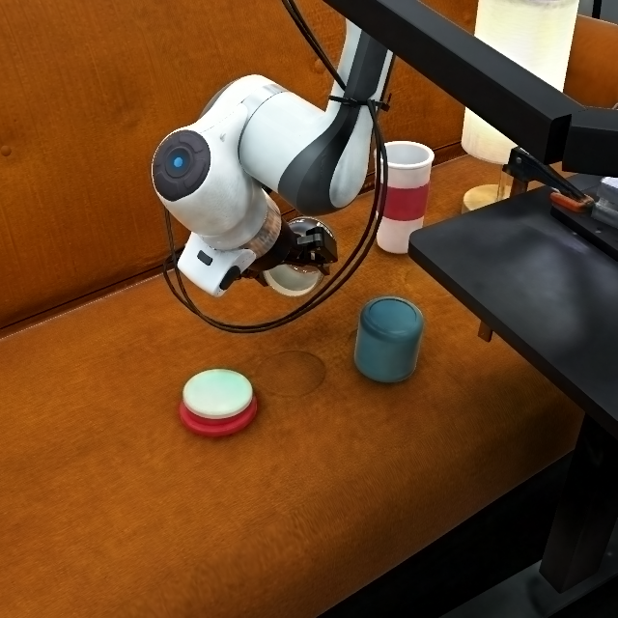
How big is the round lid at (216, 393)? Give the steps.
Real size ≈ 8.5 cm
Opposite edges: (182, 393), (252, 393)
Apparent size = 252 - 182 = 70 px
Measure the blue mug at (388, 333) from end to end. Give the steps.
Real size ≈ 11.1 cm
Opposite edges: (379, 381), (396, 297)
Apparent size = sqrt((396 - 379)^2 + (381 - 297)^2) = 86 px
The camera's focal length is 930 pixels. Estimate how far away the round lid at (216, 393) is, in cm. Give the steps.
Distance from the camera = focal length * real size / apparent size = 930 * 8.5 / 70 = 112.9 cm
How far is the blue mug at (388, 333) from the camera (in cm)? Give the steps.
Distance from the camera = focal length * real size / apparent size = 930 * 11.1 / 86 = 120.0 cm
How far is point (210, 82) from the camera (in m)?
1.405
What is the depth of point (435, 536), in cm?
122.3
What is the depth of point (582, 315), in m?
0.846
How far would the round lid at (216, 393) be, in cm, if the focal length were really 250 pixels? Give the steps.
Distance from the camera = focal length * real size / apparent size = 250 * 8.5 / 70 = 30.4 cm
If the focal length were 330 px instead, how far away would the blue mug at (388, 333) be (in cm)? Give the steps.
Distance from the camera = focal length * real size / apparent size = 330 * 11.1 / 86 = 42.6 cm
